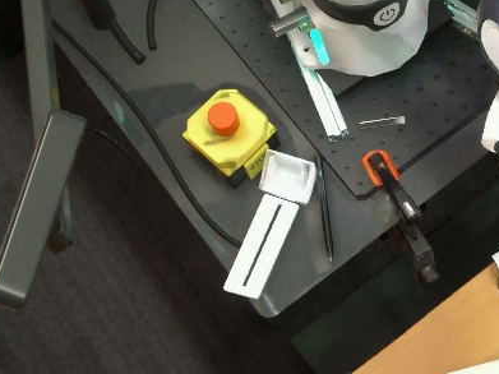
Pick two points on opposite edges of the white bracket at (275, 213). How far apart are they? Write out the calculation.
True size ≈ 16.4 cm
Endpoints: (249, 297), (293, 157)
Size in the image = √((293 − 249)² + (297 − 157)²) = 147 px
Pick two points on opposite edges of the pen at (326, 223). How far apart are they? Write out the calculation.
True size ≈ 12.8 cm
Endpoints: (317, 155), (331, 262)
Size in the image = √((331 − 317)² + (262 − 155)²) = 108 px
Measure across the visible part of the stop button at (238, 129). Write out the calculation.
True size ≈ 9.0 cm
Endpoints: (205, 163), (259, 109)
Size in the image = √((259 − 205)² + (163 − 109)²) = 76 px
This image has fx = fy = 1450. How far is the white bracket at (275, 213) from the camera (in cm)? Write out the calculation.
Distance from the camera = focal length × true size / size in the image = 1450 × 16.4 / 147 = 161.8 cm
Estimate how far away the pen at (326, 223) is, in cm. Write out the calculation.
Distance from the camera = focal length × true size / size in the image = 1450 × 12.8 / 108 = 171.9 cm
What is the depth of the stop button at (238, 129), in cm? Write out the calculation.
Distance from the camera = focal length × true size / size in the image = 1450 × 9.0 / 76 = 171.7 cm
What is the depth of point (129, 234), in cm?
242.9
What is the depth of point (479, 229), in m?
2.279
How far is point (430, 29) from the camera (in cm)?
169.1
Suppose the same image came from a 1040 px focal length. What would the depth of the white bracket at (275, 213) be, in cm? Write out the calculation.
Distance from the camera = focal length × true size / size in the image = 1040 × 16.4 / 147 = 116.0 cm
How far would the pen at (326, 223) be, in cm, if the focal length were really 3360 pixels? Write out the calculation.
Distance from the camera = focal length × true size / size in the image = 3360 × 12.8 / 108 = 398.2 cm
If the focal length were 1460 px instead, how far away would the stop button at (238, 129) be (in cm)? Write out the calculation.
Distance from the camera = focal length × true size / size in the image = 1460 × 9.0 / 76 = 172.9 cm
